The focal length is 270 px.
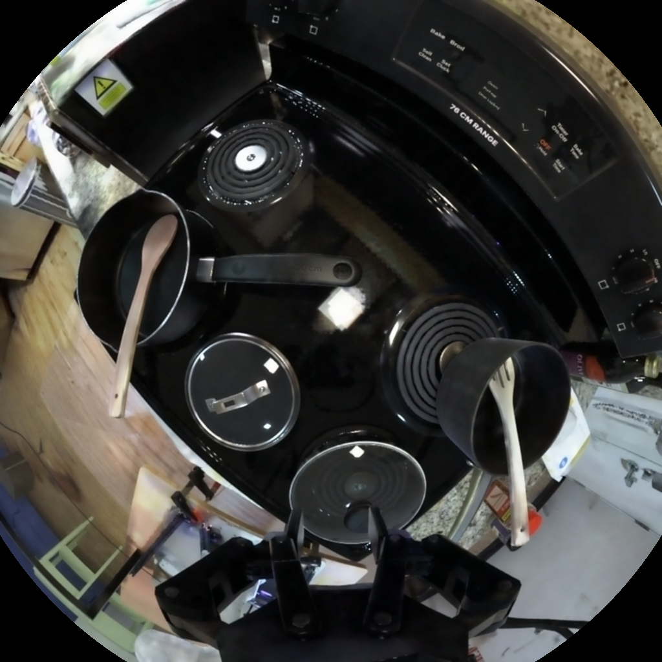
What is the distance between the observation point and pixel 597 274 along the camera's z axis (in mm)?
199

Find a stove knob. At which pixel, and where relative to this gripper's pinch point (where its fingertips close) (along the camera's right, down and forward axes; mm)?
(630, 283), offset (305, -172, 2)

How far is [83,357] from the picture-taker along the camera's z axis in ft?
4.088

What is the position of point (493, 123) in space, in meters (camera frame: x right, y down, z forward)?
(0.166, -0.212, 0.179)

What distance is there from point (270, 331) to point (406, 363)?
194 millimetres

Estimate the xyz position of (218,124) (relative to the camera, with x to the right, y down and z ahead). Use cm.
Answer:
(-20.2, -37.0, 35.0)

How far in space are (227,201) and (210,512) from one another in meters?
0.685

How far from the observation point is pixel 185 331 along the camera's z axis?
32.9cm

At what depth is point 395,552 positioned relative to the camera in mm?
90

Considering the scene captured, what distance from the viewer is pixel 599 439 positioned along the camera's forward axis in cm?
56.9

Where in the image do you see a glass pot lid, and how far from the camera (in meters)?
(257, 375), 0.350 meters

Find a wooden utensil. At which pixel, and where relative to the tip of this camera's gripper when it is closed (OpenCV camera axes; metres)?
(157, 245), offset (-0.250, -0.243, 0.167)

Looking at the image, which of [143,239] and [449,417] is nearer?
[449,417]

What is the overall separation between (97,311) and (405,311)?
45.3cm

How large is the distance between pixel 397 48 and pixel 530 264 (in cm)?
34.6

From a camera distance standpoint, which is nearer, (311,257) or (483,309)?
(311,257)

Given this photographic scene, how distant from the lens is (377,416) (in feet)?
1.219

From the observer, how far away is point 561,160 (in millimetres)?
154

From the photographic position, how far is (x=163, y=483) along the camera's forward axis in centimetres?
51.8

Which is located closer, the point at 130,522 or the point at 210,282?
the point at 210,282
